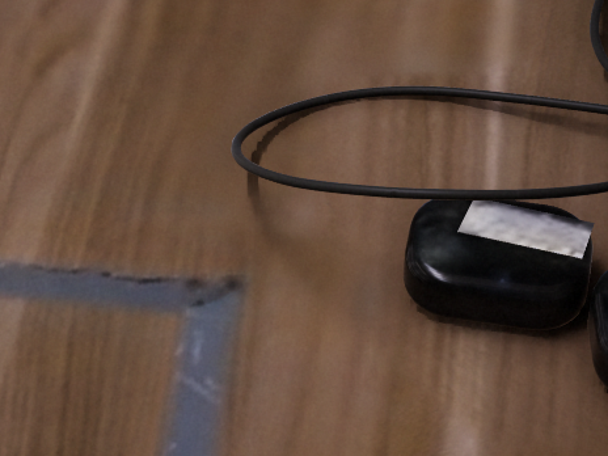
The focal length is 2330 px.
The depth of point (261,29) is 39.8 in.
The depth of point (177,28) is 39.8 in.
The depth of point (157,233) is 36.2 in.
